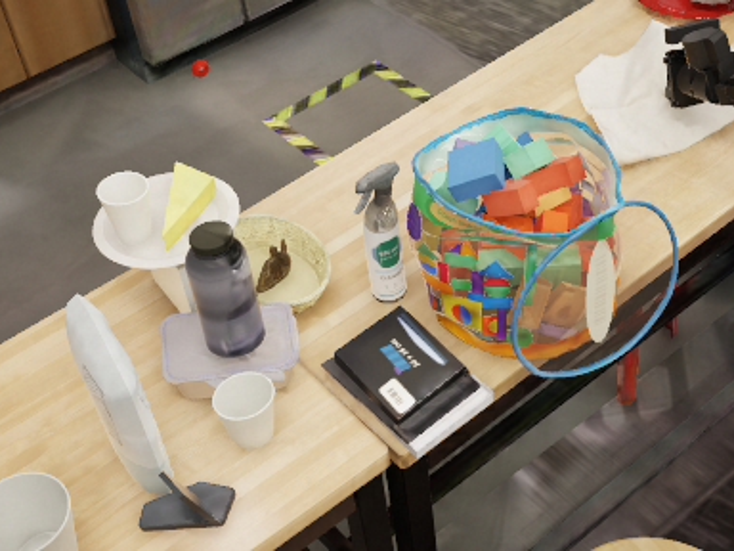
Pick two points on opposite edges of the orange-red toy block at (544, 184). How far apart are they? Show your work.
Actual span ≈ 16.2 cm
Edges: (485, 209), (583, 168)
Span in pixels = √((583 − 485)² + (209 − 168)²) = 106 px
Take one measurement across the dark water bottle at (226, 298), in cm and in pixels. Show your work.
Actual span ≈ 9.1 cm
Edges: (194, 307), (255, 291)
Span in pixels = √((255 − 194)² + (307 − 291)²) = 63 px
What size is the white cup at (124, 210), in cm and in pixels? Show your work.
Actual span ≈ 11.1 cm
Edges: (121, 172), (127, 244)
Span in pixels = √((127 − 121)² + (244 − 172)²) = 72 px
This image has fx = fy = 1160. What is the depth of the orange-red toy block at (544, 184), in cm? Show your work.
Distance = focal length × actual span / span in pixels = 1160 × 16.2 / 106 = 177.3 cm
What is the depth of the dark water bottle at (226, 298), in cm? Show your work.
Distance = focal length × actual span / span in pixels = 1160 × 9.1 / 63 = 167.6 cm
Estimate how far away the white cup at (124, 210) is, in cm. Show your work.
Distance = focal length × actual span / span in pixels = 1160 × 11.1 / 72 = 178.8 cm
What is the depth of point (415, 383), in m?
1.688
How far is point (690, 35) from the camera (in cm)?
192.2
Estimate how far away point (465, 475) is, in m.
2.433
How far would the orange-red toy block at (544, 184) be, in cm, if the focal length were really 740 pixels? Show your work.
Distance = focal length × actual span / span in pixels = 740 × 16.2 / 106 = 113.1 cm
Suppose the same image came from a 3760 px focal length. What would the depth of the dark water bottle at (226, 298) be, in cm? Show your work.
Distance = focal length × actual span / span in pixels = 3760 × 9.1 / 63 = 543.1 cm
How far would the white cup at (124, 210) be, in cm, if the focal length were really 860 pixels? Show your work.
Distance = focal length × actual span / span in pixels = 860 × 11.1 / 72 = 132.6 cm
